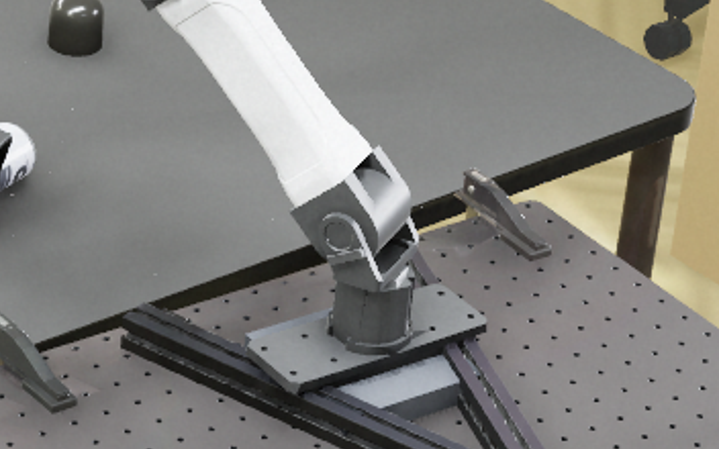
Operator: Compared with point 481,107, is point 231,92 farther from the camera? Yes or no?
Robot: No.
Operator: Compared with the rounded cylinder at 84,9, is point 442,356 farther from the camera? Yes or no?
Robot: No.
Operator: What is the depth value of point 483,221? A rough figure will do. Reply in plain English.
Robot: The depth is 10 ft.
